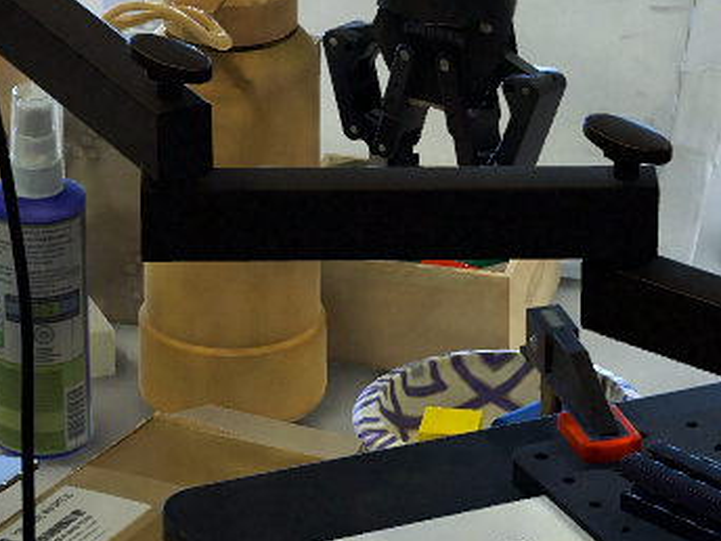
**Question:** Distance from camera to the spot at (481,508): does it exceed 1.5 metres?
**Answer:** Yes

**Question:** How much more remote from the camera is the spot at (66,334) than the spot at (351,252)?
**Answer:** About 0.95 metres further away.

**Question:** From this vantage point, how far off is the spot at (254,99)?
**Answer:** Its depth is about 2.70 metres.

